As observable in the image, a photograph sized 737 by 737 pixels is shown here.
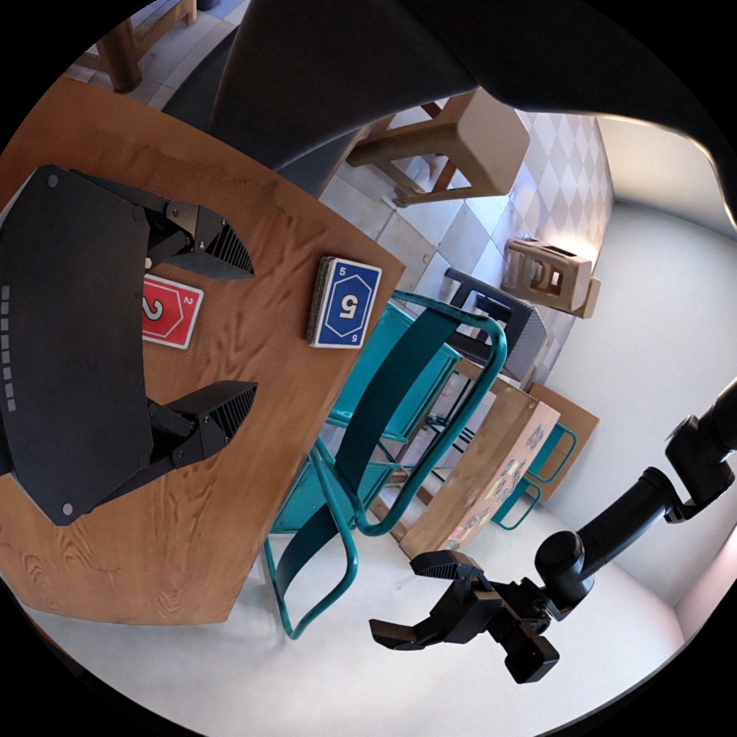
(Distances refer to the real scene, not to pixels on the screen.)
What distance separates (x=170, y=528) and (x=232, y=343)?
27.0 centimetres

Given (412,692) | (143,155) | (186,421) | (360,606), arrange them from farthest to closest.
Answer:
(360,606)
(412,692)
(143,155)
(186,421)

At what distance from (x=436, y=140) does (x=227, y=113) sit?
514 mm

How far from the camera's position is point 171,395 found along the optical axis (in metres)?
0.23

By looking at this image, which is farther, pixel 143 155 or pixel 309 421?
pixel 309 421

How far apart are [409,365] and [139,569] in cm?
54.5

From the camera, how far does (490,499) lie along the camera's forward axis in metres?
1.04

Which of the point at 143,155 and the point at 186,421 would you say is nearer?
the point at 186,421

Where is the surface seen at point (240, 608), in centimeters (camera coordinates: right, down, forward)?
(-32.5, 60.9, 51.7)

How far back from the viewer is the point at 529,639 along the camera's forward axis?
187mm

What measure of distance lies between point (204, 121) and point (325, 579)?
126.6cm

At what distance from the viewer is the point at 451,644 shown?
638 millimetres

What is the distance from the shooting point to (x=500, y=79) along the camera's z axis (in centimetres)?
9.6

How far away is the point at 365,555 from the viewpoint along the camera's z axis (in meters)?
0.95

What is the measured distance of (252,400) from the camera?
0.16 metres

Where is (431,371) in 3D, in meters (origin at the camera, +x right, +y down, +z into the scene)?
(0.189, 0.008, 0.863)

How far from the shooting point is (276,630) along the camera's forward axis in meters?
0.51
